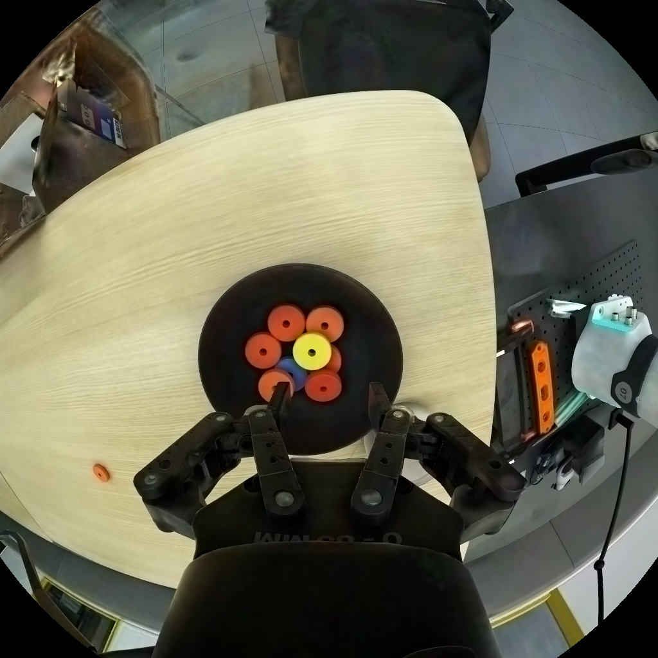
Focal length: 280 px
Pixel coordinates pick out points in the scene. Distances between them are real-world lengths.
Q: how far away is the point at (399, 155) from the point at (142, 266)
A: As the crow flies, the point at (142, 266) to the point at (399, 155) is 30 centimeters.
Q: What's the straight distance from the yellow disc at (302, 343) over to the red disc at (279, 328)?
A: The yellow disc at (302, 343) and the red disc at (279, 328) are 3 centimeters apart.
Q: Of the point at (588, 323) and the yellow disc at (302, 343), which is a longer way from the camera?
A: Of the point at (588, 323) and the yellow disc at (302, 343), the one farther from the camera is the point at (588, 323).
